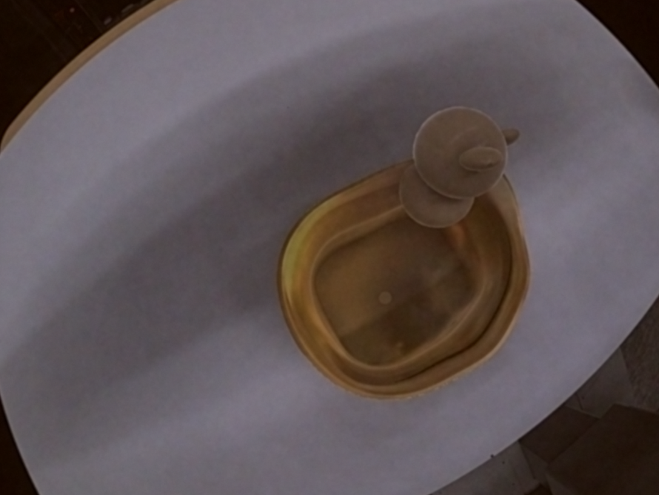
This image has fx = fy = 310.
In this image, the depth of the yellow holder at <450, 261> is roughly 154 mm.
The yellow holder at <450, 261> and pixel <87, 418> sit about 269 mm from each other.
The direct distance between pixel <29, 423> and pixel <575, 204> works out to 481 mm.
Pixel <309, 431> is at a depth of 144 mm.
